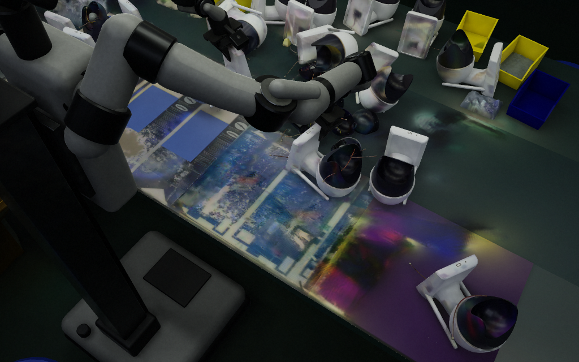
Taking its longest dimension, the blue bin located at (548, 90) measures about 0.18 metres.
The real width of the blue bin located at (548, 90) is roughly 0.11 metres.
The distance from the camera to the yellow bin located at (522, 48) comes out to 1.65 metres.
